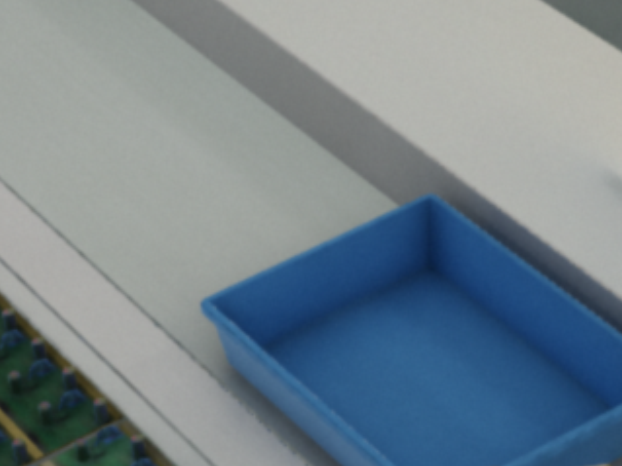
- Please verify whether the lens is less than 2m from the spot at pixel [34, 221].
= yes
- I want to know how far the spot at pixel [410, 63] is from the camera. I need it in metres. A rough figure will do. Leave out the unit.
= 1.7
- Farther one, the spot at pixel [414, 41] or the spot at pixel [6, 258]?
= spot at pixel [414, 41]
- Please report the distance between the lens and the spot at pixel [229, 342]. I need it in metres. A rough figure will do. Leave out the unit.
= 1.3
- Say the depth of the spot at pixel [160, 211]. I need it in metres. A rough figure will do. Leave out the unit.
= 1.4
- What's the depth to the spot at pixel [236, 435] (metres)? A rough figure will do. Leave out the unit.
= 1.3
